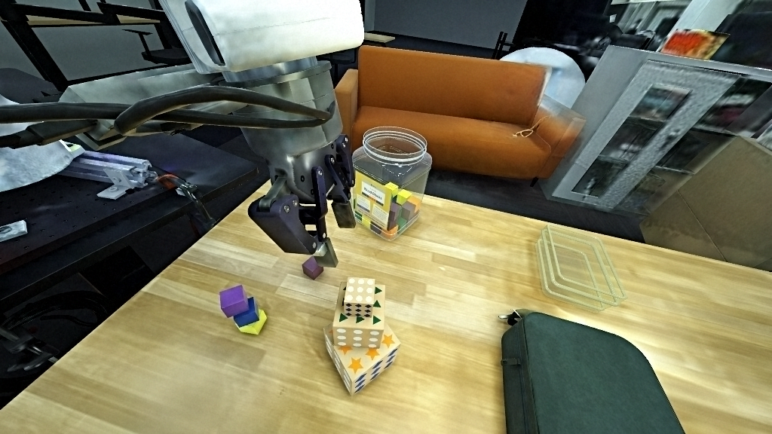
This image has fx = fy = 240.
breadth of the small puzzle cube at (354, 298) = 0.029 metres
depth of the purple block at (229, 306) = 0.294 metres
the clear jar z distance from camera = 0.443 metres
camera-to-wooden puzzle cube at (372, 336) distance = 0.257 metres
